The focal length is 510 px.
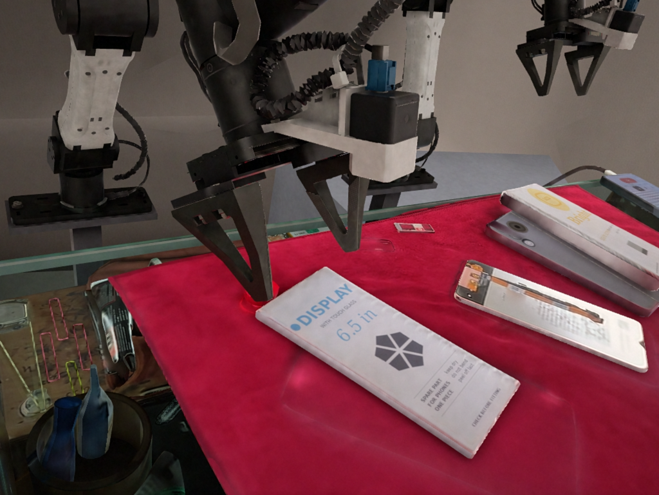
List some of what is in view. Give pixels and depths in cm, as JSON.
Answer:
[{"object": "charging phone", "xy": [649, 203], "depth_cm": 70.5}, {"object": "white lcd box", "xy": [593, 231], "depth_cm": 55.8}, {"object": "replacement screen", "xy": [629, 343], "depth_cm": 43.7}, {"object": "white display box", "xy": [313, 309], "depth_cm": 39.0}]

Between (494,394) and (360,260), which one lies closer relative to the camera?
(494,394)

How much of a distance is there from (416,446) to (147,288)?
8.69 inches

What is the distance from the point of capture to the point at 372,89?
28.5 centimetres

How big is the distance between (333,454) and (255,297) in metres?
0.108

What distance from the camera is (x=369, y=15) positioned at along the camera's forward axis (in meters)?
0.262

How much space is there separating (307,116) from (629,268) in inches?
14.89

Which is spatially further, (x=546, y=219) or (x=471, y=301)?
(x=546, y=219)

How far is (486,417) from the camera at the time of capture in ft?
1.097

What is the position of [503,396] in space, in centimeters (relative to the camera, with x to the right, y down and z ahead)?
(12.0, 10.2, 35.4)

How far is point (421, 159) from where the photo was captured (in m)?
1.160

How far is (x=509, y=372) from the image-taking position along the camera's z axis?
385 millimetres

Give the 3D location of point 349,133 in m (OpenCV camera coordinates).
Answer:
(0.011, -0.065, 0.295)

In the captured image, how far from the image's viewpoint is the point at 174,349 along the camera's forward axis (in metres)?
0.340

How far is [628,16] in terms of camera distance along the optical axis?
0.697 metres

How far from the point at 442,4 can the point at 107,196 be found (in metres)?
0.690

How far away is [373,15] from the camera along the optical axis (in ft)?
0.851

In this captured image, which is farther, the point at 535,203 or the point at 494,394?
the point at 535,203
